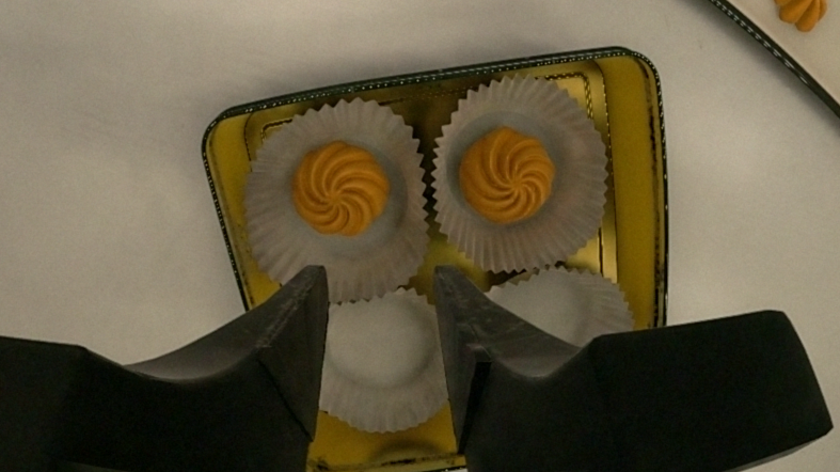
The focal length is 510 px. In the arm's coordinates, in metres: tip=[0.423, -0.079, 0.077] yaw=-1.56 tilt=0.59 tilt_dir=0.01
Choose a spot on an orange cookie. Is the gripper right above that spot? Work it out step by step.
Orange cookie: at (509, 194)
Where the gripper would land: (383, 200)
Offset right in the image ≈ 0.054 m
Offset up in the image ≈ 0.002 m
Image right, in the arm's axes = (cos(yaw), sin(yaw)) = (cos(-1.56), sin(-1.56)) = (0.011, -1.000)
Image up, in the arm's axes = (-sin(yaw), cos(yaw)) = (1.000, 0.011)
Move = offset right · image right + offset up · image up = 0.054 · (0.011, -1.000) + 0.002 · (1.000, 0.011) = (0.003, -0.054) m
New position = tip + move = (0.423, -0.079) + (0.003, -0.054) = (0.426, -0.133) m
Length of the move = √(0.003² + (-0.054)²) = 0.054 m
Lined up (within 0.02 m)? 0.054 ≥ 0.02, so no
